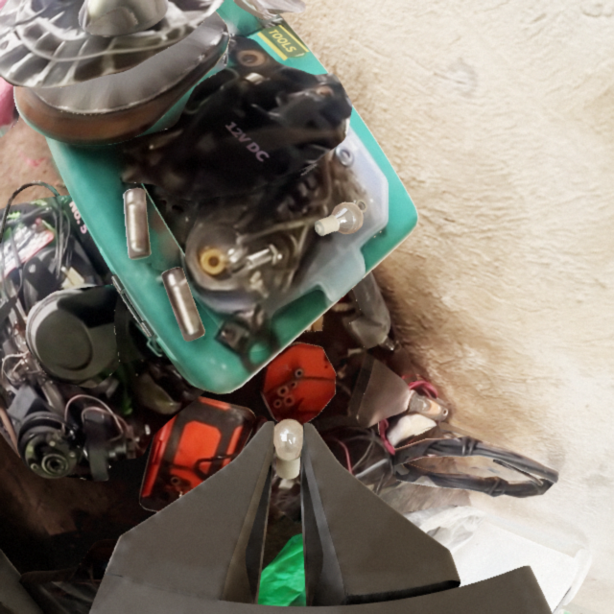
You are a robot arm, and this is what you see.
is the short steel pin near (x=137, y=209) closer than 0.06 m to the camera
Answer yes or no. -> No
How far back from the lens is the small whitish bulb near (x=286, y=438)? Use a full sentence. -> The distance from the camera to the small whitish bulb near (x=286, y=438) is 0.103 m.
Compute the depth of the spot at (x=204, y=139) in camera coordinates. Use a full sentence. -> The z-distance from the camera to the spot at (x=204, y=139) is 0.138 m.
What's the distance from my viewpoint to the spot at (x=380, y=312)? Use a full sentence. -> From the lens, the spot at (x=380, y=312) is about 0.424 m away.
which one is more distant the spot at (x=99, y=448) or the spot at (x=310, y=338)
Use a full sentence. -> In terms of distance to the camera, between the spot at (x=99, y=448) and the spot at (x=310, y=338) the larger belongs to the spot at (x=310, y=338).
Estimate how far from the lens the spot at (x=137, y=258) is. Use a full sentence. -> Seen from the camera, the spot at (x=137, y=258) lies at a depth of 0.137 m.
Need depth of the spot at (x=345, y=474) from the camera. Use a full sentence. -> From where the picture was taken, the spot at (x=345, y=474) is about 0.068 m away.
